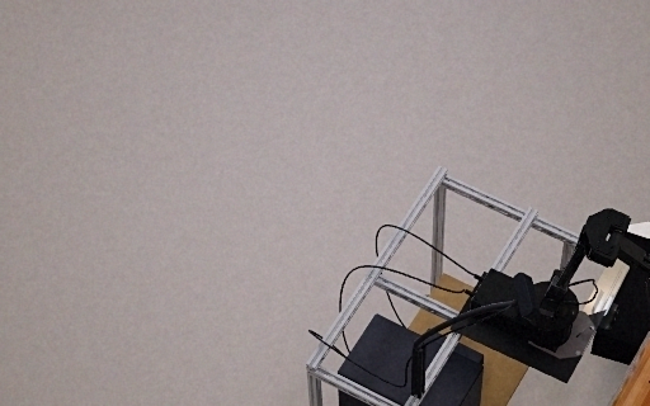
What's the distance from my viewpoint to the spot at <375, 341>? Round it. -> 12 ft
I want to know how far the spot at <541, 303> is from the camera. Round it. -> 11 ft
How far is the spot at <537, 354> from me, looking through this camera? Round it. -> 11 ft
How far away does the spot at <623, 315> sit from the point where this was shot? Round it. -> 13 ft
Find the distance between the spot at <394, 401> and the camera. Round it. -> 12 ft
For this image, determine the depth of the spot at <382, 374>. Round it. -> 12 ft
